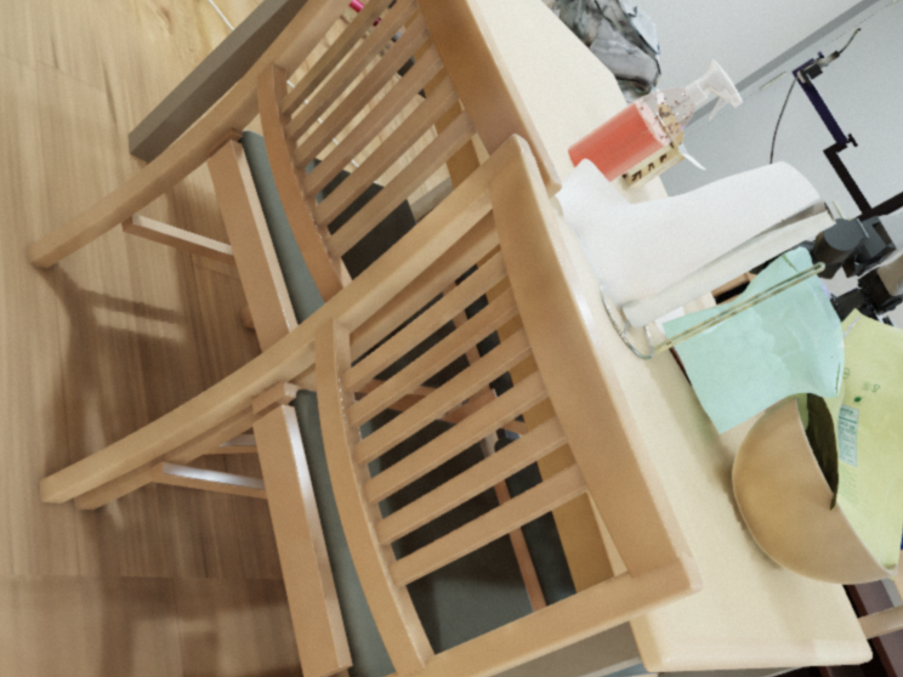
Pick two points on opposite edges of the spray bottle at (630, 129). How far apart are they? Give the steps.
Real size ≈ 8.3 cm
Opposite edges: (619, 112), (649, 157)
Size in pixels = √((649 − 619)² + (157 − 112)²) = 54 px
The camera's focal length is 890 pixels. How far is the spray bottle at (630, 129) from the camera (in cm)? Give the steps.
Depth = focal length × real size ÷ size in pixels = 890 × 8.3 ÷ 54 = 136.8 cm
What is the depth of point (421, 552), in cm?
87.3
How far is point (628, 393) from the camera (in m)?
1.077
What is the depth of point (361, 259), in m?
1.398
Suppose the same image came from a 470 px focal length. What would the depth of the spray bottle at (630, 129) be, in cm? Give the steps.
Depth = focal length × real size ÷ size in pixels = 470 × 8.3 ÷ 54 = 72.2 cm
